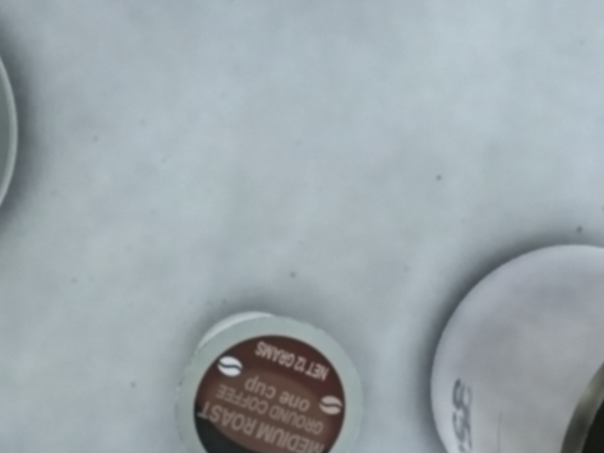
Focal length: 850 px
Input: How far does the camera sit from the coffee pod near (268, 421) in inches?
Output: Approximately 8.6 inches.
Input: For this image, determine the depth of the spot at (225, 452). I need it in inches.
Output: Depth: 8.6 inches.
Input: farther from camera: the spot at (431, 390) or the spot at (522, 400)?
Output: The spot at (431, 390) is further.
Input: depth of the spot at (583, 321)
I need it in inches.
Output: It's roughly 8.0 inches from the lens.
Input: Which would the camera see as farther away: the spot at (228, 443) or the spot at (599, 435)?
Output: The spot at (599, 435) sits farther back.
